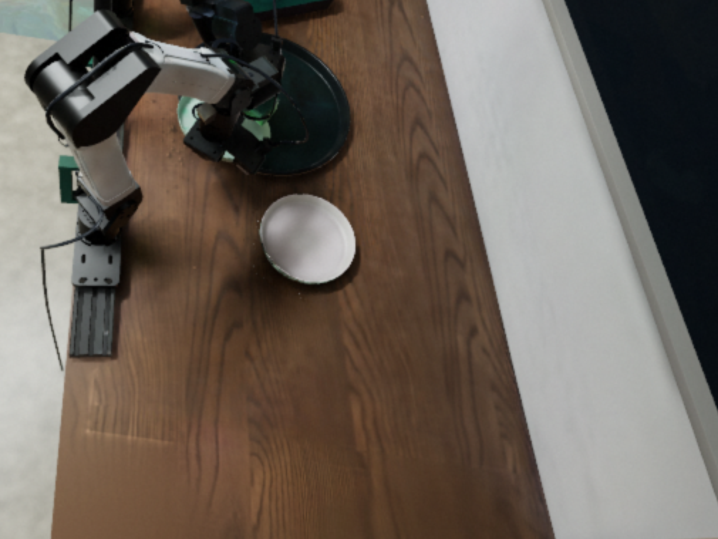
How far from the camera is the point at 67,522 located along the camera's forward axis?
2.847ft

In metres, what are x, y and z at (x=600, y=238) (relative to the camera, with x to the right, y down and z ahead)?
(0.398, -0.053, 1.024)

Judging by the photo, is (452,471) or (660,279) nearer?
(660,279)

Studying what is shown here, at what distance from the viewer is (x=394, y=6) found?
5.097ft

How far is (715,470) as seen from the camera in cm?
83.2

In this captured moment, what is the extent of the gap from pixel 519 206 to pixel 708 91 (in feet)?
1.356

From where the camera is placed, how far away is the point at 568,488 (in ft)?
3.585

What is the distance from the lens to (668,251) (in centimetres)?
94.3

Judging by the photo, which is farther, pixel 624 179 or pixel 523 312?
pixel 523 312

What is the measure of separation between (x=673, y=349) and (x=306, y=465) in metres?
0.579

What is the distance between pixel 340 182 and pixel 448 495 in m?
0.620

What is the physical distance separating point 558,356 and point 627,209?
0.293 m

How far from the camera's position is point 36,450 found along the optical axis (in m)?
1.535

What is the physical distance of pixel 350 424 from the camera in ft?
3.506

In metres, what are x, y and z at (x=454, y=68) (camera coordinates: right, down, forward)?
(0.231, -0.486, 1.471)

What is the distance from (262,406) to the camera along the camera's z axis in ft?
3.368
